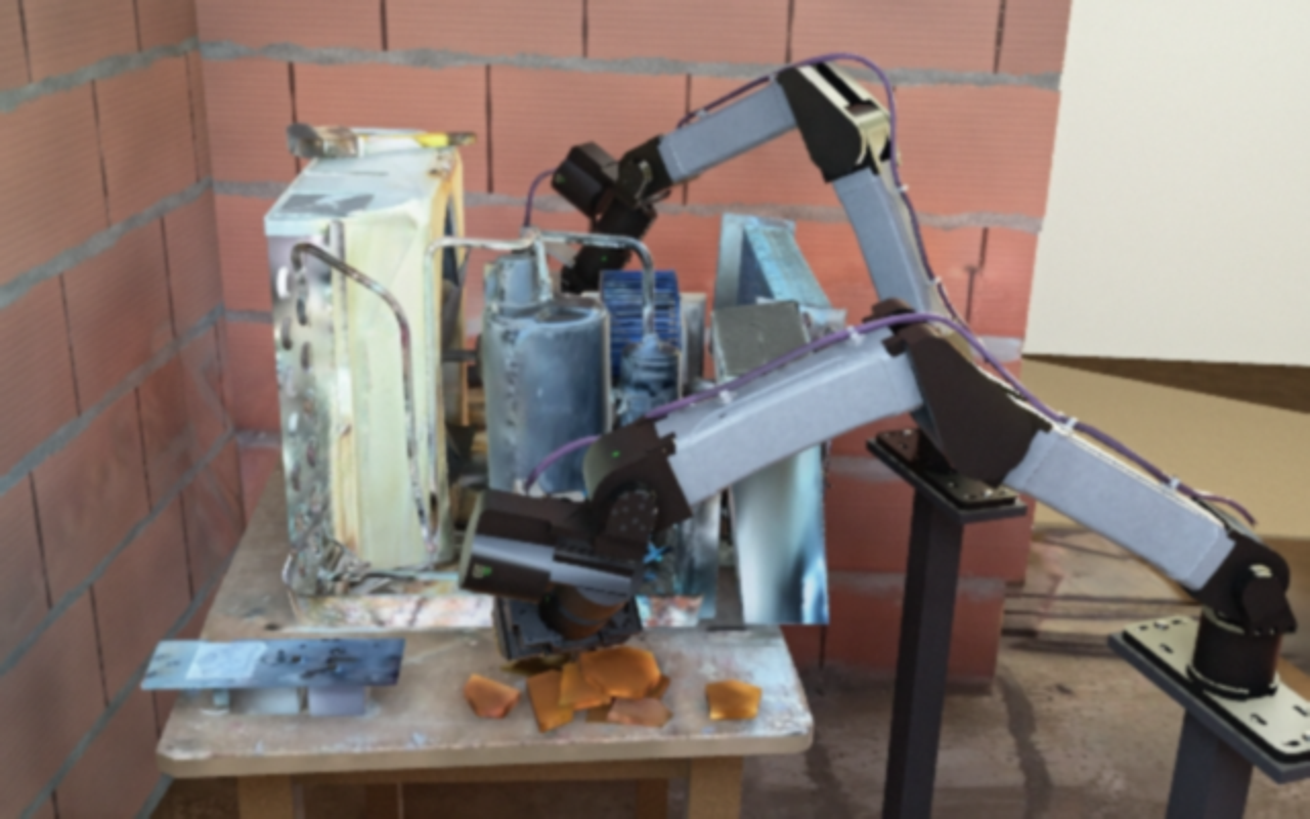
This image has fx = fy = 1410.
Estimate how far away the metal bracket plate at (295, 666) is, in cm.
107.1
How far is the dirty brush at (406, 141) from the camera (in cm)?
141.0
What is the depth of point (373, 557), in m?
1.257
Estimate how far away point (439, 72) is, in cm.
209.1
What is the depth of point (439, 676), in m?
1.163
